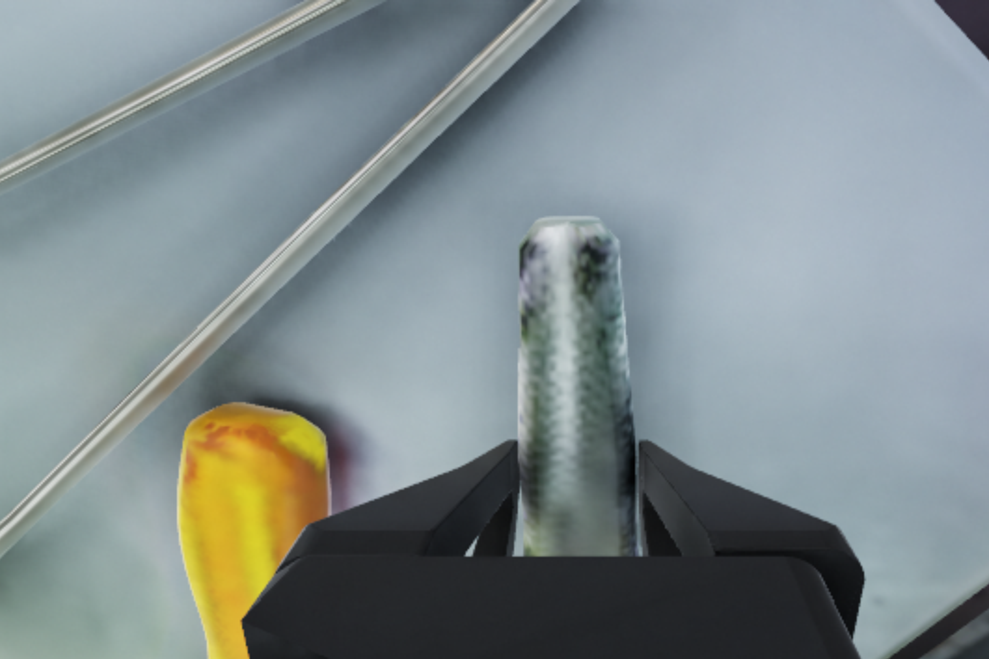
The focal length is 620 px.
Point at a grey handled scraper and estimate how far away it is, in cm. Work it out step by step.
Position in the image: (600, 511)
Opposite edges: (518, 387), (631, 385)
Apparent span = √((631 - 518)² + (387 - 385)²) = 113 px
Actual span ≈ 2.6 cm
Depth = focal length · actual span / apparent span = 620 · 2.6 / 113 = 14.3 cm
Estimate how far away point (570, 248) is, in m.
0.125
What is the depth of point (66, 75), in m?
0.146
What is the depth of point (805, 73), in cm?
14.6
